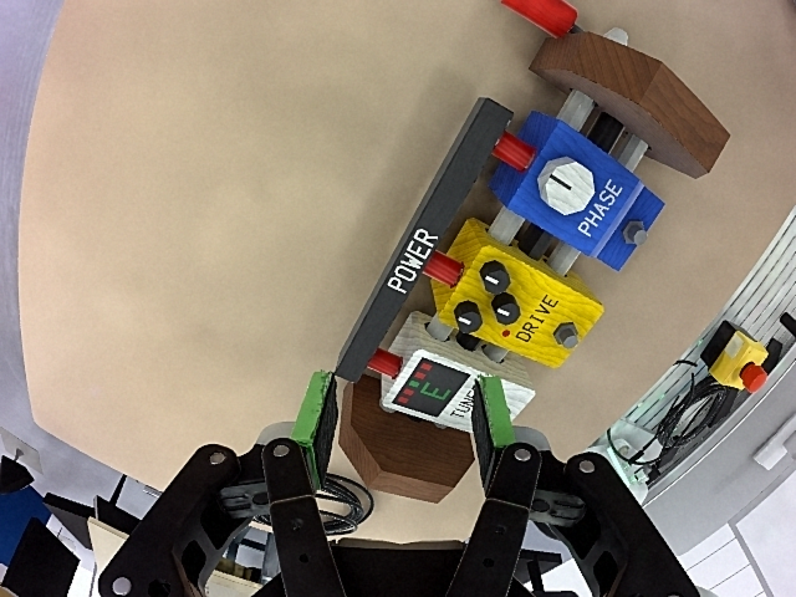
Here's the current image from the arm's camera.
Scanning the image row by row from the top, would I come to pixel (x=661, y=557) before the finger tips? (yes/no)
No.

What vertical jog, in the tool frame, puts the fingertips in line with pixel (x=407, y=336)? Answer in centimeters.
Down 3.9 cm.

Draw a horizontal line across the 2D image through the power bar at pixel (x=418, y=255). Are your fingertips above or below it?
Below.

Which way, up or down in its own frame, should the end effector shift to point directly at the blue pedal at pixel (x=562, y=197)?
Up.

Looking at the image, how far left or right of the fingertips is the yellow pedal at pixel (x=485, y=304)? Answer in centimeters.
Right 4.5 cm.

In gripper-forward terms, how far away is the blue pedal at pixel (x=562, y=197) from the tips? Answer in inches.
2.6 in.

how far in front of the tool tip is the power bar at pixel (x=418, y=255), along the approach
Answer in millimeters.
78 mm.

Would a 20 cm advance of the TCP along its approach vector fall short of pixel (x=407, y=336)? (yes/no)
No.

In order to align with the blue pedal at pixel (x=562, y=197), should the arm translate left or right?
Right.

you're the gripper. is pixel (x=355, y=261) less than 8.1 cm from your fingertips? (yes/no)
No.

